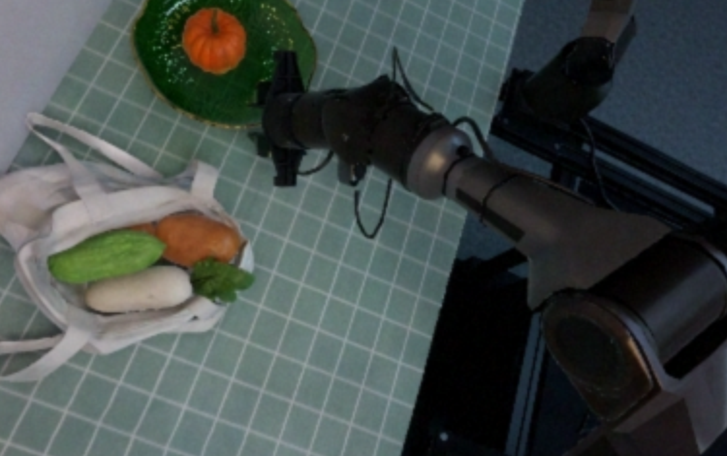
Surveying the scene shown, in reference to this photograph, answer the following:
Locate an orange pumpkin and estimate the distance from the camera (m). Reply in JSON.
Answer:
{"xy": [220, 41], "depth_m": 0.662}

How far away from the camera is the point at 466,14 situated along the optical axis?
914 millimetres

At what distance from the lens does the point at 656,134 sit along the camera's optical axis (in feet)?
7.005

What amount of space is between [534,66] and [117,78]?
1.728 meters

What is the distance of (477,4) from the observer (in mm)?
931

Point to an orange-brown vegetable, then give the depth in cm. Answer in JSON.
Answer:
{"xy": [220, 241], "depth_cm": 54.0}

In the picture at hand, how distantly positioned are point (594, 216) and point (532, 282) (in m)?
0.053

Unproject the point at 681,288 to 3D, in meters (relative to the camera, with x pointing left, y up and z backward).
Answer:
(-0.167, -0.033, -0.290)

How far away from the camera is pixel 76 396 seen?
1.693ft

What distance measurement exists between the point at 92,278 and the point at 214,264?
0.131 metres

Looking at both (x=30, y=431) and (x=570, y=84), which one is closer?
(x=30, y=431)

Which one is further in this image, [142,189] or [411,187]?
[142,189]

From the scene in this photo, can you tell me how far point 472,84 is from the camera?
865 millimetres

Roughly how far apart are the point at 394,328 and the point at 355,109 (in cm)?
35.0

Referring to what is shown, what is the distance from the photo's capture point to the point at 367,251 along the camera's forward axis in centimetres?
69.8

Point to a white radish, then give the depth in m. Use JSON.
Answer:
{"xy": [158, 288], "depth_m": 0.518}

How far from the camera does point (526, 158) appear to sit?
6.147 feet

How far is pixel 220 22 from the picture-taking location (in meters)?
0.674

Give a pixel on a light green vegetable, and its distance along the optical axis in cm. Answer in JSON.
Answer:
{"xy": [84, 266], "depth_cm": 49.7}

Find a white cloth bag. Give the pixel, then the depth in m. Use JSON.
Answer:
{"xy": [39, 210], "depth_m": 0.499}

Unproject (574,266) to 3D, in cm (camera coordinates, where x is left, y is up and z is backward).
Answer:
(-11.4, -2.2, -29.2)

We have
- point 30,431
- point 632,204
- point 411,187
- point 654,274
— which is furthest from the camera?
point 632,204
